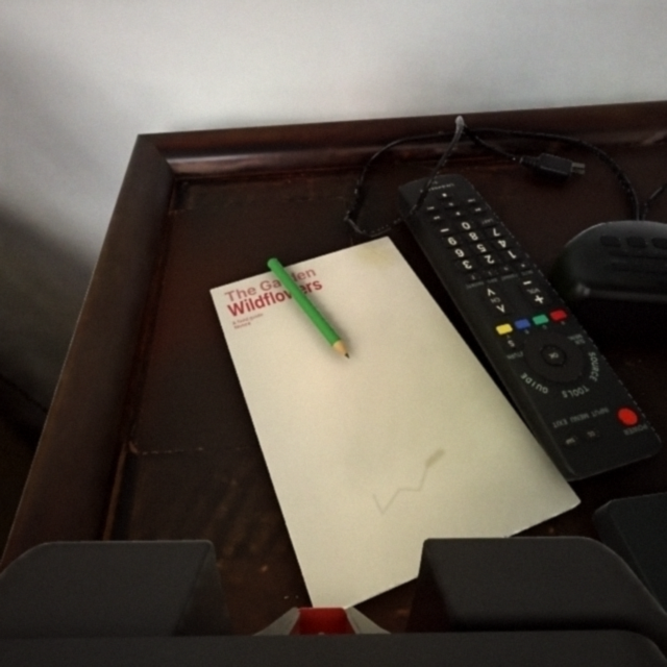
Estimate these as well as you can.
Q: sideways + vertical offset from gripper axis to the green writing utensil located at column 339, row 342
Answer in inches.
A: right 0.4, up 1.9
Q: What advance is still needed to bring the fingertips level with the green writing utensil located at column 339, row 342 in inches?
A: 4.9
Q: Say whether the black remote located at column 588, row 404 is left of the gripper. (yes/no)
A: no
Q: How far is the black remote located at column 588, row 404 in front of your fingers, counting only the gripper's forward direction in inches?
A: 3.3
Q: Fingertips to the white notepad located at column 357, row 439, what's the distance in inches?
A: 3.4
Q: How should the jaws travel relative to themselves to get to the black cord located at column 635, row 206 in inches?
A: right 8.9, up 4.5, forward 8.9
